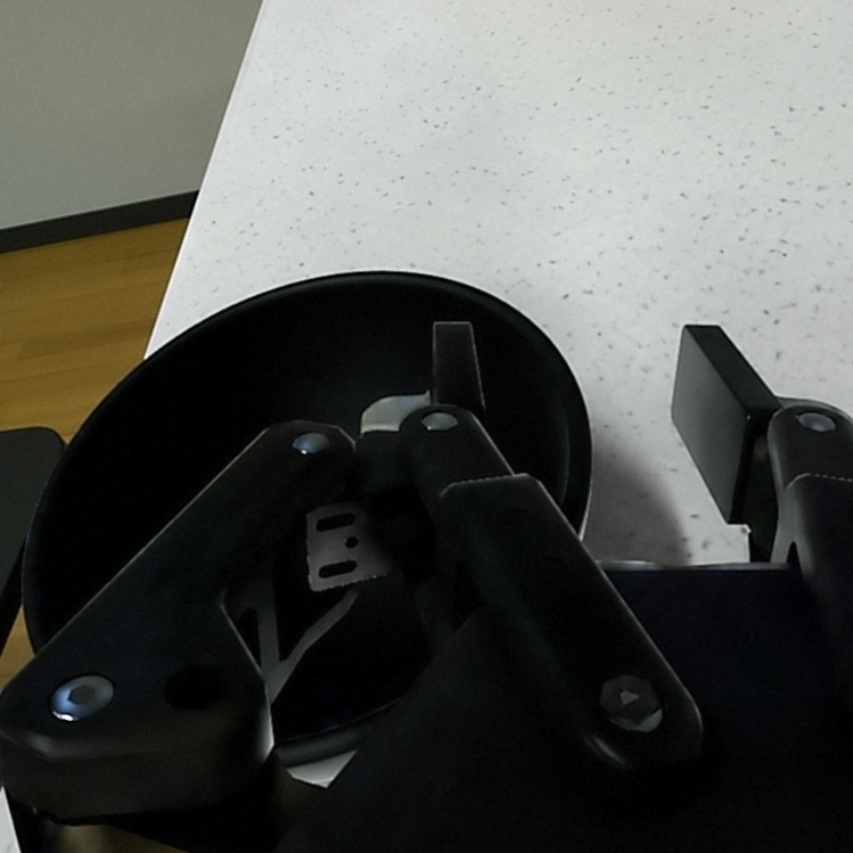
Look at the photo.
lateral offset of the surface at 679,441 from the gripper fingers? Tell me briefly.
4.1 cm right, more or less.
lateral offset of the surface at 769,308 from the gripper fingers? Tell me briefly.
7.7 cm right, more or less.
Distance from the jaw tips to the surface at 679,441 along the approach axis? Tell me briefly.
5.1 cm along the approach axis.
Estimate how much forward motion is left before the fingertips come level with the surface at 769,308. Tell me briefly.
That'd be 8.9 cm.
